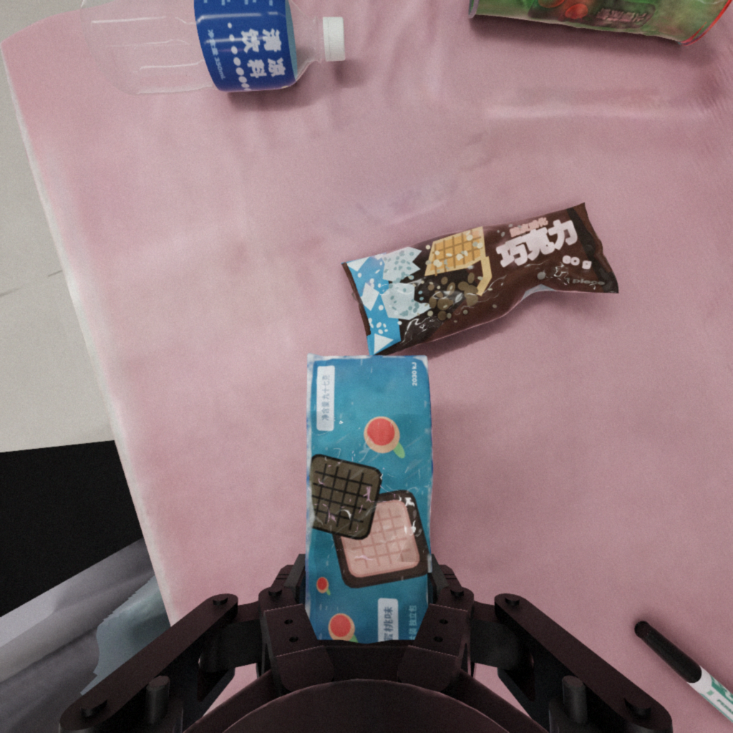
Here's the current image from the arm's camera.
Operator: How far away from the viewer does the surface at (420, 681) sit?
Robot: 0.080 m.
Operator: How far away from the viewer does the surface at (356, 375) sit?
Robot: 0.164 m.
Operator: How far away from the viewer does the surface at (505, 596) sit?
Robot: 0.129 m.
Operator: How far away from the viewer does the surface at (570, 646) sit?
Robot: 0.104 m.
